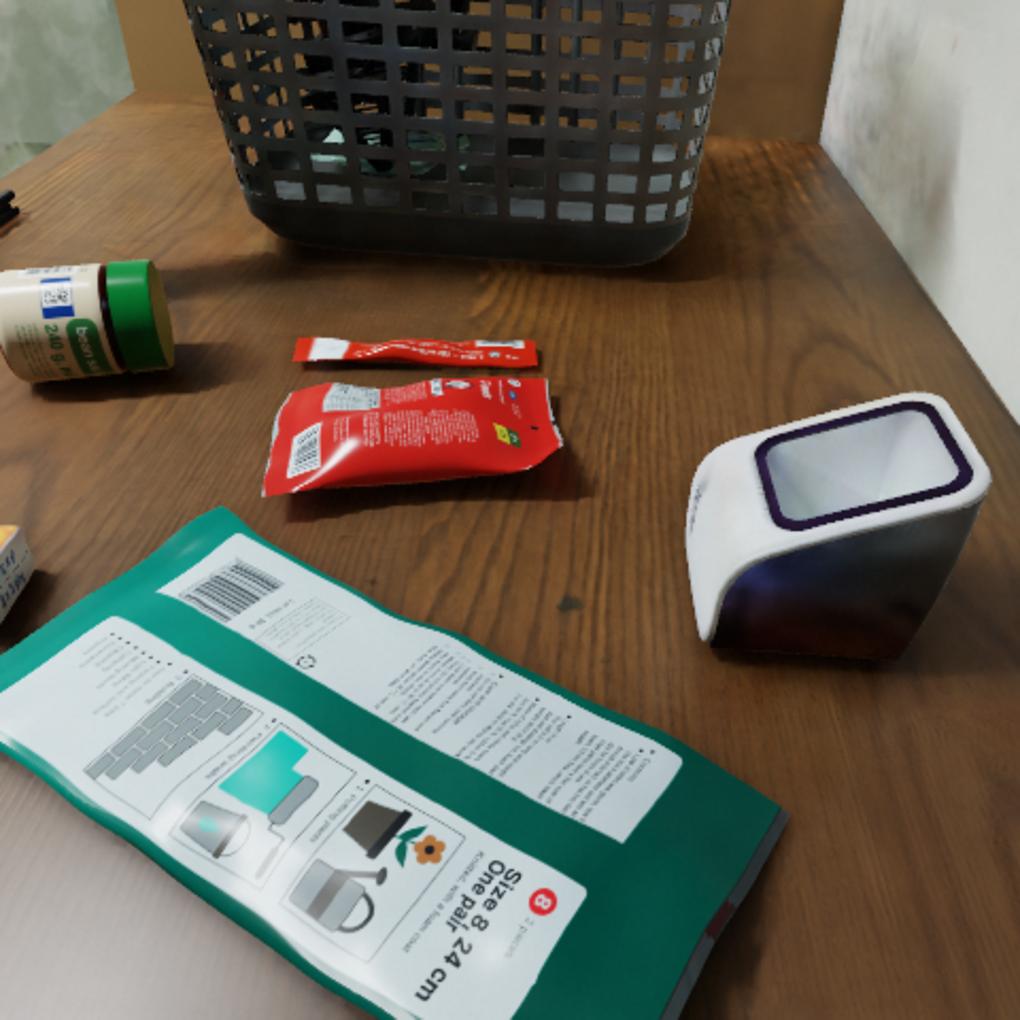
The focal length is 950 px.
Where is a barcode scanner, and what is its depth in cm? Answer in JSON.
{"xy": [893, 517], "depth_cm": 37.3}
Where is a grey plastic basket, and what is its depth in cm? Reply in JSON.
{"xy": [519, 166], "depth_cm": 68.9}
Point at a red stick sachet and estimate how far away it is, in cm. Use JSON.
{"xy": [455, 353], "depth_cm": 61.2}
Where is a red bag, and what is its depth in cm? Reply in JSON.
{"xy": [421, 438], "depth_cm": 49.3}
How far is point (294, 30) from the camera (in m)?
1.063
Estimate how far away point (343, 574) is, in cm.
44.7
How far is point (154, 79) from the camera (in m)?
1.108
